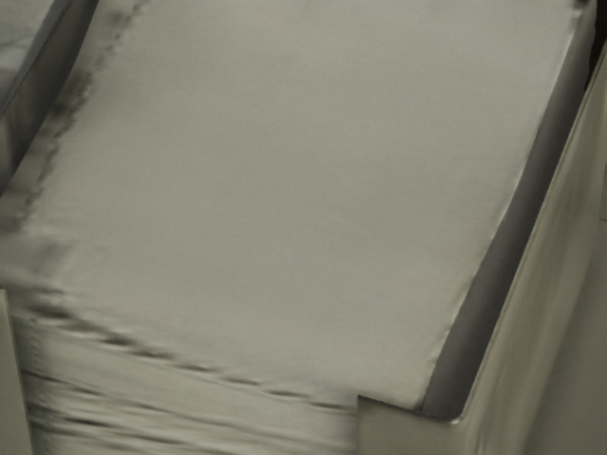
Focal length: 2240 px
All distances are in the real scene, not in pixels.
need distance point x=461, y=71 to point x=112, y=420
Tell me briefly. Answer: It comes to 13cm.
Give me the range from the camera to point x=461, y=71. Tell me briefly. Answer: About 59cm.
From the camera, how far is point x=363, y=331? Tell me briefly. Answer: The depth is 55cm.
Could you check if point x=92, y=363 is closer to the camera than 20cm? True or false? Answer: False.
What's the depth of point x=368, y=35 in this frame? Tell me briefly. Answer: Maybe 60cm.
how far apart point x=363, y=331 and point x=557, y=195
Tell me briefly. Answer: Approximately 6cm.
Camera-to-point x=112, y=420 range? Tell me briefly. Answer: Approximately 57cm.
